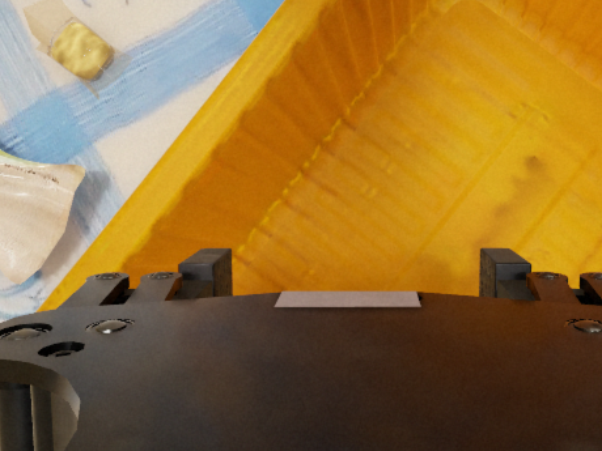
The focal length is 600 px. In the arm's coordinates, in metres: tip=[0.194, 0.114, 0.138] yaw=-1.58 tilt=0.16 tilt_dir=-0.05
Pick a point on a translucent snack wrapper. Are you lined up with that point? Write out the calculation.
Translucent snack wrapper: pixel (32, 209)
Where the gripper would land: (357, 260)
Error right in the picture ≈ -0.127 m
Error up in the picture ≈ 0.021 m
Picture right, in the arm's axes = (cos(yaw), sin(yaw)) = (cos(-1.58), sin(-1.58)) = (-0.009, -1.000)
Picture up, in the arm's axes = (-sin(yaw), cos(yaw)) = (1.000, -0.009)
Move = error right × picture right + error up × picture up = -0.127 × (-0.009, -1.000) + 0.021 × (1.000, -0.009) = (0.022, 0.127) m
Goal = tip + move = (0.194, 0.114) + (0.022, 0.127) = (0.216, 0.241) m
Distance to move = √(0.022² + 0.127²) = 0.129 m
Lined up (within 0.02 m)? 0.129 ≥ 0.02, so no
